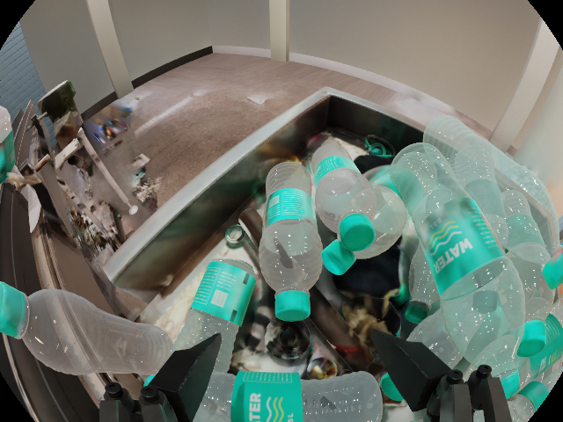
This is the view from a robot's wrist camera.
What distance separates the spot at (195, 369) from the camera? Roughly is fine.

Around 3 inches.

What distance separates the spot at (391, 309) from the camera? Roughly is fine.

Around 9 inches.

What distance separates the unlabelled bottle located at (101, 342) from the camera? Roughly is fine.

Around 4 inches.

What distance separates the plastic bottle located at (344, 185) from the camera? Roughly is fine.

Around 8 inches.

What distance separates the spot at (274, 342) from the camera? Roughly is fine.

Around 9 inches.

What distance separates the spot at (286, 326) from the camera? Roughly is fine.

Around 9 inches.

